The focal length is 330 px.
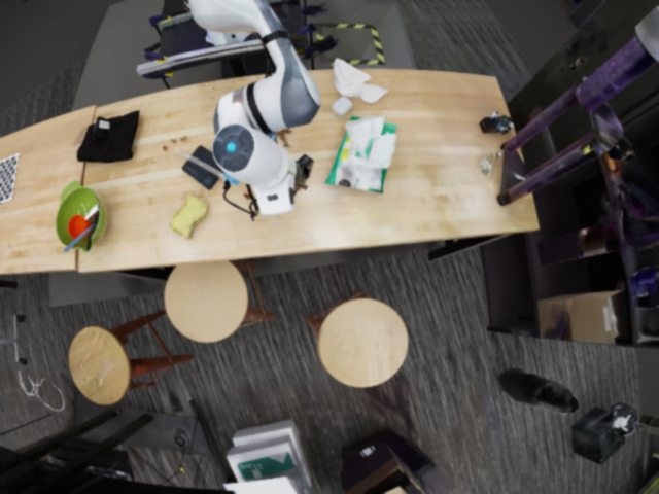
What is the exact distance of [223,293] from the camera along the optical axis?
1171mm

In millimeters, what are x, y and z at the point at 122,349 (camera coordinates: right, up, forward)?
(-824, -407, 1088)

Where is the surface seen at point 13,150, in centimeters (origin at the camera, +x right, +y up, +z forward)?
(-129.9, 39.6, 87.2)

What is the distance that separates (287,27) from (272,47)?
78.3cm

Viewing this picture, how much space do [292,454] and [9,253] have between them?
1.569 m

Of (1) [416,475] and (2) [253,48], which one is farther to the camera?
(1) [416,475]

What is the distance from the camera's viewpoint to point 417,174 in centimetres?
94.2

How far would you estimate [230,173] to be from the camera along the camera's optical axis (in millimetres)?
476

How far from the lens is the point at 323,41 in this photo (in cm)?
110.3

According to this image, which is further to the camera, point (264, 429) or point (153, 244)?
point (264, 429)

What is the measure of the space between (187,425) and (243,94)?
5.644 ft

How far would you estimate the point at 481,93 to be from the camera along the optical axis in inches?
39.92

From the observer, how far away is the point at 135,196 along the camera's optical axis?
34.69 inches

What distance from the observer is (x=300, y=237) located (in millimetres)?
891

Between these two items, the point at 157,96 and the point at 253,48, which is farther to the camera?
the point at 253,48

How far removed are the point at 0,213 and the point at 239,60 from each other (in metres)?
1.199

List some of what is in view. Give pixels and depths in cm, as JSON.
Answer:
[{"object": "red measuring cup", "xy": [78, 227], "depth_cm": 82.5}, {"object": "white tissue", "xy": [343, 83], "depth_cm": 92.2}, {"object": "yellow sponge", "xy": [184, 225], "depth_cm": 84.9}, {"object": "purple stand", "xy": [596, 105], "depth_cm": 50.0}, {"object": "black folded cloth", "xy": [120, 132], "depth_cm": 85.7}, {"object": "green bowl", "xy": [83, 203], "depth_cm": 84.0}]

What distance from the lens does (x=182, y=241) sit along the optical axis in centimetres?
86.9
